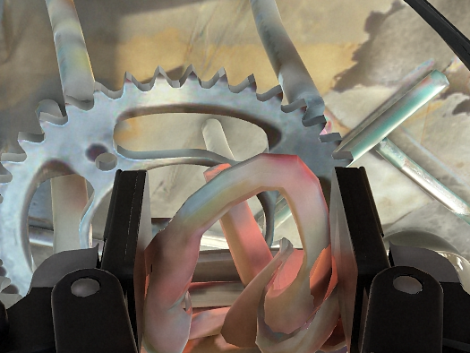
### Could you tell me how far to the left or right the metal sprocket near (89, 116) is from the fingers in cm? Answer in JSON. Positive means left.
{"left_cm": 5.9}

